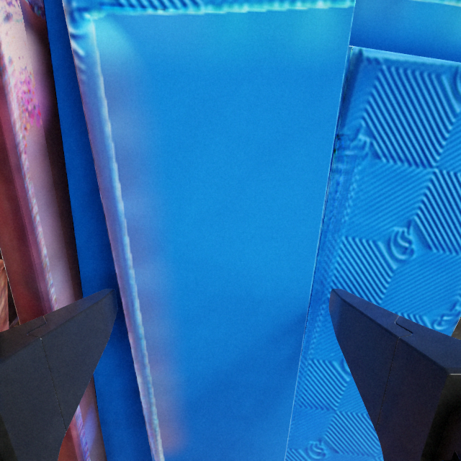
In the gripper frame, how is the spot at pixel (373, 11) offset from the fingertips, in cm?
Right: 5.7 cm, up: 10.3 cm, forward: 3.9 cm
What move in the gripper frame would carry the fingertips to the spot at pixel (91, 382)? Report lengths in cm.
Left: 6.8 cm, down: 6.3 cm, forward: 1.5 cm
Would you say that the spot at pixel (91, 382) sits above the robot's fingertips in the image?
No
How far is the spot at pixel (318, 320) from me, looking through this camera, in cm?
About 18.9 cm
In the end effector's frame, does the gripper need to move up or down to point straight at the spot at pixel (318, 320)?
Down
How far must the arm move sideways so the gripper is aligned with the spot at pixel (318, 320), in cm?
Right: 4.4 cm
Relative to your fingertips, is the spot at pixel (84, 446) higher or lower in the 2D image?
Lower
